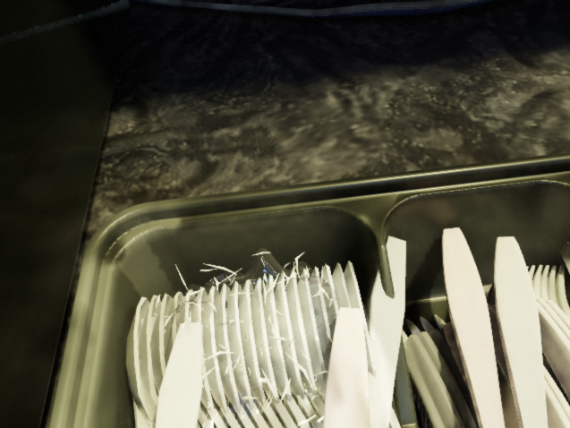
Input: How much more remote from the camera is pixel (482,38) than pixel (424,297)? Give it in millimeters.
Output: 146 millimetres.
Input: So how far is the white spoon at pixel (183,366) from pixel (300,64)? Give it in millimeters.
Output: 279 millimetres.
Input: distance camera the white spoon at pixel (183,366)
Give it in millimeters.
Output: 182 millimetres.
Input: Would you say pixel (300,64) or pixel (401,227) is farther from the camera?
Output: Pixel (300,64).
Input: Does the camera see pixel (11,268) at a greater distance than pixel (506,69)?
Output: Nope.
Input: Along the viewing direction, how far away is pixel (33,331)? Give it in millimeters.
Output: 230 millimetres.
